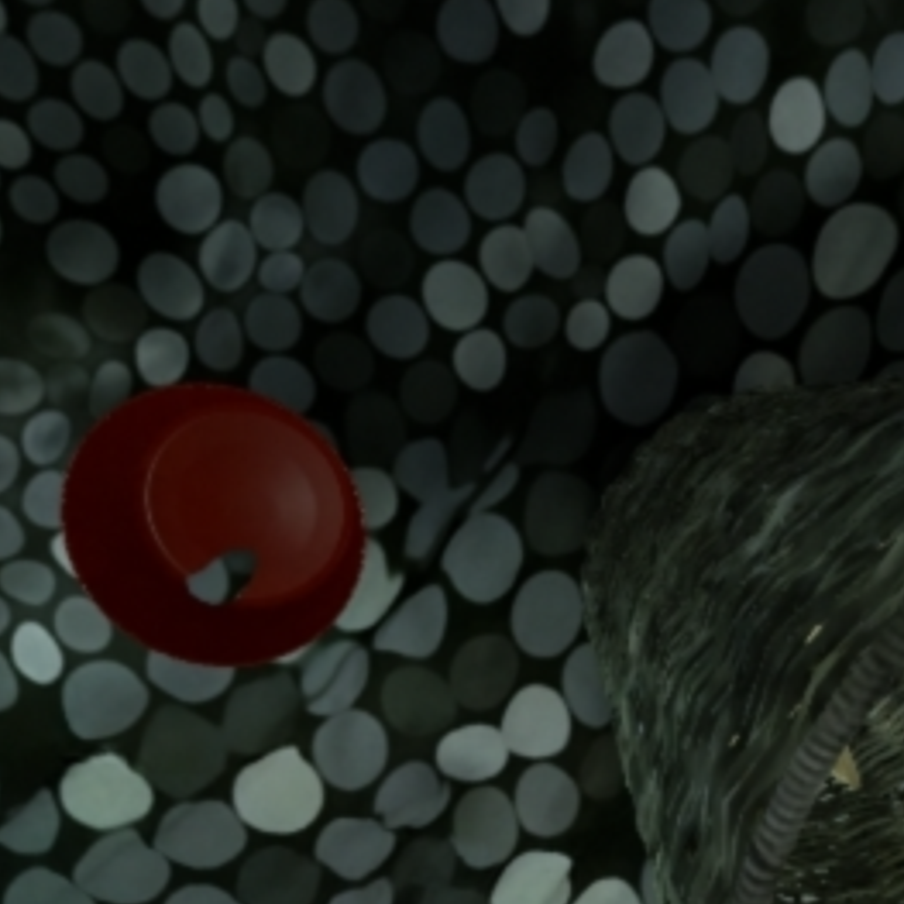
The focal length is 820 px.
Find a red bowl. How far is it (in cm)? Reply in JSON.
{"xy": [235, 452], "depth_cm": 37.0}
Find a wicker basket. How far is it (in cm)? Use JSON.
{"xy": [699, 613], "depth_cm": 24.4}
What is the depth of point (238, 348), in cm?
36.8
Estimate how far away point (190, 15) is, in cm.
33.5
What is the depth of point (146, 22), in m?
0.338
